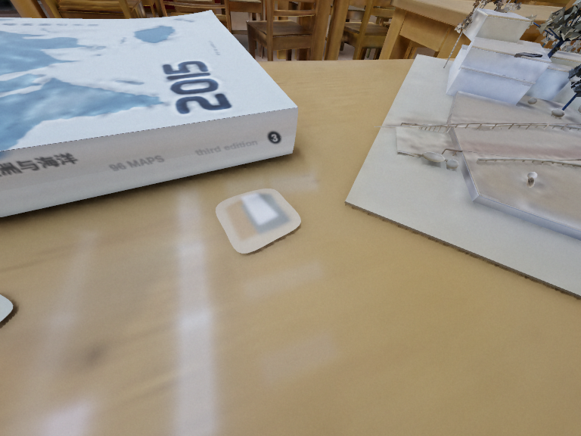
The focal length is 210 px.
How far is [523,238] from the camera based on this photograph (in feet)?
0.346

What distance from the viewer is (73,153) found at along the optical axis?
8.8 centimetres

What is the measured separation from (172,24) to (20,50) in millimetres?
112

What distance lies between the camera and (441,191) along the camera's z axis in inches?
4.85

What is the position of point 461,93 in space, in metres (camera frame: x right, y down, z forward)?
(0.167, -0.121, 0.209)

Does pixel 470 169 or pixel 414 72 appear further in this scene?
pixel 414 72

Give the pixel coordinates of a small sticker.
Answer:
(265,206)

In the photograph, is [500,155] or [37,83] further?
[500,155]

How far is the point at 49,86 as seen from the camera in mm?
111

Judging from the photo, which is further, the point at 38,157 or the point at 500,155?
the point at 500,155

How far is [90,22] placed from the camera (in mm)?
184

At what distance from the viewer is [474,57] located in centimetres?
19.5

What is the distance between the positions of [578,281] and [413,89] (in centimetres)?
21.1

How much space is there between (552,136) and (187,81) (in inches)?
10.46

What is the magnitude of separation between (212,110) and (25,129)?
0.075m

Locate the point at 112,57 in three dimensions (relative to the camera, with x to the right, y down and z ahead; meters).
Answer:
(-0.117, -0.105, 0.141)

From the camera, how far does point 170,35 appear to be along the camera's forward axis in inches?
6.96

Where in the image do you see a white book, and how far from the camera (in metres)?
(194, 121), 0.102 metres

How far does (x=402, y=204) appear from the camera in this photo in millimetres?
115
